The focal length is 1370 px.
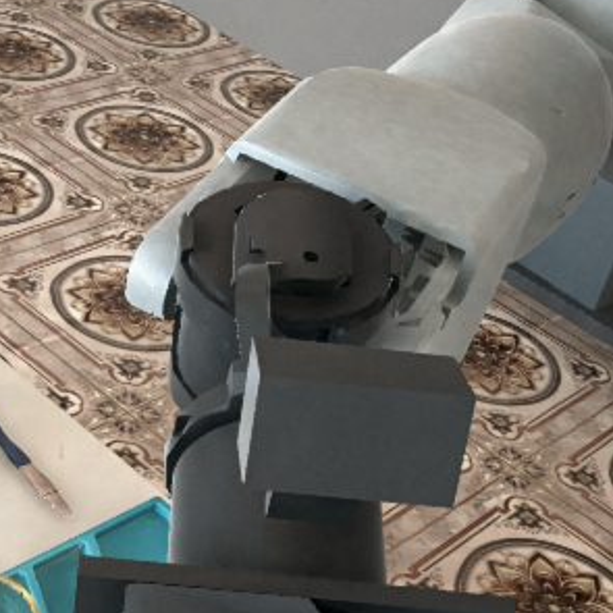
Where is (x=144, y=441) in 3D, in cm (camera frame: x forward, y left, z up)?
(189.4, 22.6, -18.8)

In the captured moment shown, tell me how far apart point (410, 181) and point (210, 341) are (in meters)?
0.10

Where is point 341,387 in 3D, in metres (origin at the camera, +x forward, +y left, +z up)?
(0.261, -0.007, -0.015)

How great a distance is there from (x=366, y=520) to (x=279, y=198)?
107 mm

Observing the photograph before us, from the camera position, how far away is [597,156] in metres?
0.63

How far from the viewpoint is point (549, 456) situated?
2089 mm

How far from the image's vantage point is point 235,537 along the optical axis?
32.9 cm

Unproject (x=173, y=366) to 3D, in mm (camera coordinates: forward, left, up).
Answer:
(425, 41, -19)

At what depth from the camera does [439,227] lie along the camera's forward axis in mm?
440

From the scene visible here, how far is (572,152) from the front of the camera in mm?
585

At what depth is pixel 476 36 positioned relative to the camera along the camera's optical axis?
602mm

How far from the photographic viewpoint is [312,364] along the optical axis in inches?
10.56

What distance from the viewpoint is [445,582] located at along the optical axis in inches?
70.73

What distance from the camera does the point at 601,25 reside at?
74.4cm

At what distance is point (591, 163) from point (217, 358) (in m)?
0.27
